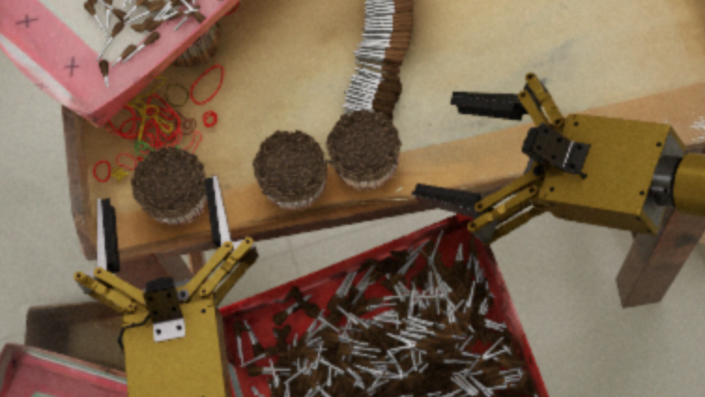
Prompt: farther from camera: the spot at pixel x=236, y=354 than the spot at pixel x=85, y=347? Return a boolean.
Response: False

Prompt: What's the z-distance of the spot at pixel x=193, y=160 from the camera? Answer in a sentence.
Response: From the viewpoint of this photo, the spot at pixel x=193, y=160 is 129 cm away.

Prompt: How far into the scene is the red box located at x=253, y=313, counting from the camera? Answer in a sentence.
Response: The camera sees the red box located at x=253, y=313 at a depth of 149 cm.

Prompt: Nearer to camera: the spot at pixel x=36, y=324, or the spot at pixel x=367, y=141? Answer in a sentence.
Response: Between the spot at pixel x=36, y=324 and the spot at pixel x=367, y=141, the lens is nearest to the spot at pixel x=367, y=141.

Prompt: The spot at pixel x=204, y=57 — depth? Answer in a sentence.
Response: The spot at pixel x=204, y=57 lies at roughly 136 cm from the camera.

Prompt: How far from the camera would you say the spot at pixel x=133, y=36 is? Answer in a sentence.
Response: The range from the camera to the spot at pixel x=133, y=36 is 133 cm.

